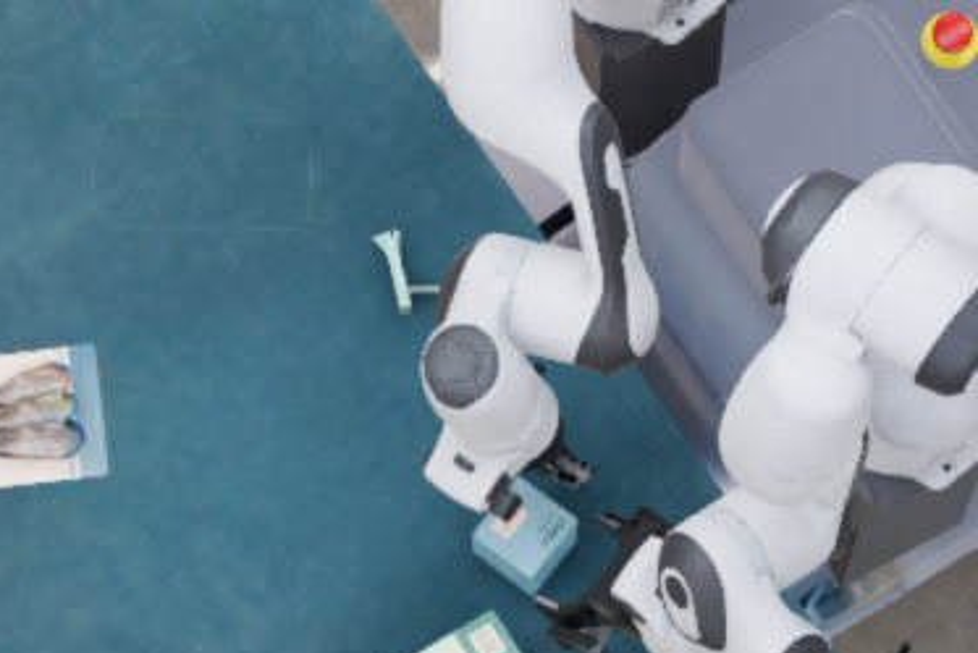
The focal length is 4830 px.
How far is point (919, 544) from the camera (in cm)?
487.5
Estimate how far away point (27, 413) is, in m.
4.539
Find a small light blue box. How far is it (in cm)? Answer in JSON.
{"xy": [544, 523], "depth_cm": 442.2}
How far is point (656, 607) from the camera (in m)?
4.234
